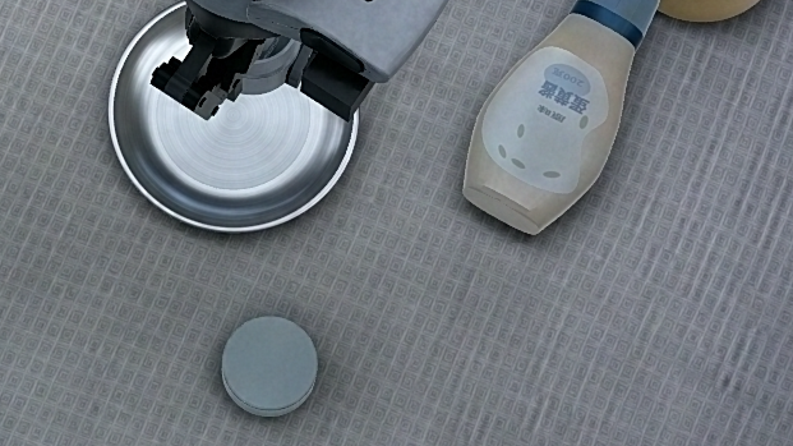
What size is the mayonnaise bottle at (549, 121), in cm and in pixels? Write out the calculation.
Physical span ≈ 12.9 cm
Edges: (500, 220), (606, 9)
Span in the image = √((606 - 500)² + (220 - 9)²) = 236 px
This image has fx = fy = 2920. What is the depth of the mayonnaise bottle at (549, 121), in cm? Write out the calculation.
Depth = focal length × physical span / span in the image = 2920 × 12.9 / 236 = 159.6 cm
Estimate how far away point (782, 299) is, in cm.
159.9
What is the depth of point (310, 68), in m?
1.246
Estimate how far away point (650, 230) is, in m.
1.610
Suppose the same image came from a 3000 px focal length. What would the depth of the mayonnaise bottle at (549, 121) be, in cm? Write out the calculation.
Depth = focal length × physical span / span in the image = 3000 × 12.9 / 236 = 164.0 cm
